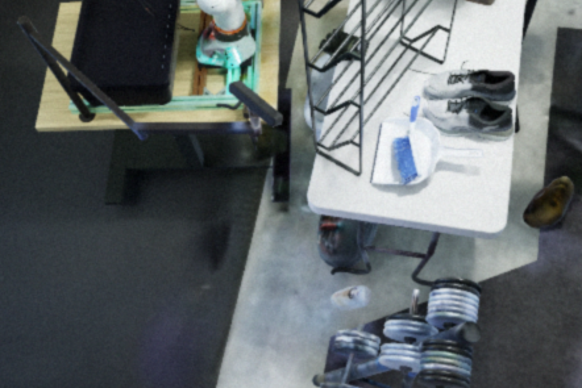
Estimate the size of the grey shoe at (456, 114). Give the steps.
True span ≈ 27.7 cm
Endpoints: (422, 111), (513, 120)
Apparent span = sqrt((513 - 422)^2 + (120 - 111)^2) = 91 px
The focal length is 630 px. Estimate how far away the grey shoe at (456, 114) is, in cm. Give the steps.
Distance from the camera = focal length * true span / apparent span = 630 * 27.7 / 91 = 191.8 cm
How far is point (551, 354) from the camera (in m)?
2.56
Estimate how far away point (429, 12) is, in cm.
222.9
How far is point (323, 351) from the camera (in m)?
2.68
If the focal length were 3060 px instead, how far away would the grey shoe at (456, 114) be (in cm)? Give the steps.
Distance from the camera = focal length * true span / apparent span = 3060 * 27.7 / 91 = 931.5 cm
